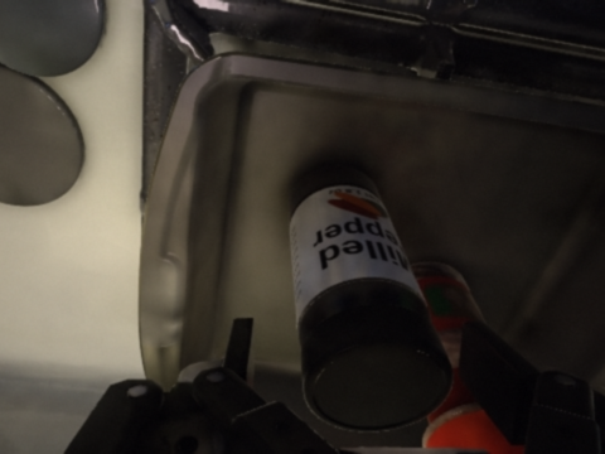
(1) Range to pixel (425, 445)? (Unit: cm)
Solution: about 18.4 cm
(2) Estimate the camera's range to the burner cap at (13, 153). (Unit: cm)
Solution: about 22.4 cm
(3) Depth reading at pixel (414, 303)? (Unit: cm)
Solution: about 14.3 cm
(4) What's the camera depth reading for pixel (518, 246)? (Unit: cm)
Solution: about 24.6 cm
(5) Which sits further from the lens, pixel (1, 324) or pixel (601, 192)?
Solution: pixel (1, 324)
